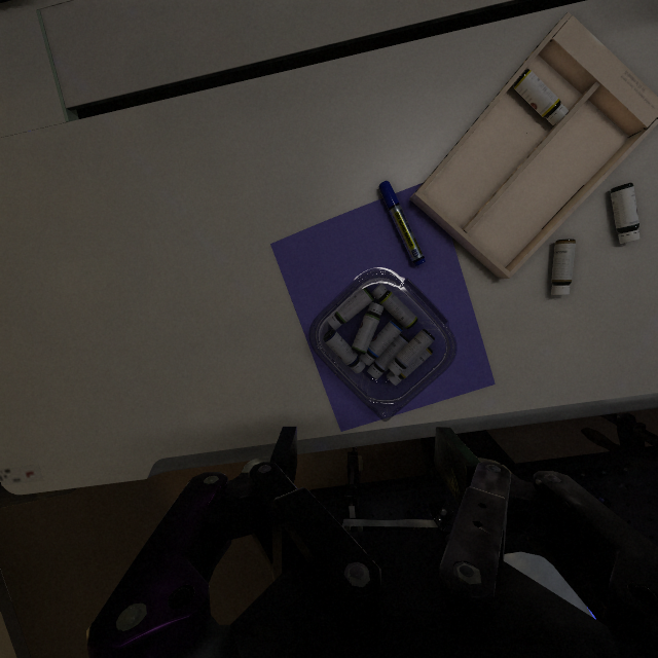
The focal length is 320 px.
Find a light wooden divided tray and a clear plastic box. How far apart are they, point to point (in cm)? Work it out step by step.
Light wooden divided tray: at (491, 167), depth ≈ 46.4 cm
Clear plastic box: at (403, 344), depth ≈ 44.4 cm
Difference in the image plane ≈ 28.7 cm
Depth difference = 46.4 - 44.4 = 2.0 cm
Straight-line distance = √(difference in the image plane² + depth difference²) = √(28.7² + 2.0²) = 28.8 cm
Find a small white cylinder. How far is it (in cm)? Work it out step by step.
Location: (540, 101)
Opposite edges: (520, 77), (554, 110)
Size in the image = √((554 - 520)² + (110 - 77)²) = 47 px
Real size ≈ 6.3 cm
Distance = focal length · real size / size in the image = 320 · 6.3 / 47 = 42.9 cm
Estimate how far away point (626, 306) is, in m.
0.48
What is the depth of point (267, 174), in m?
0.49
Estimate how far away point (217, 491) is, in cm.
11.0
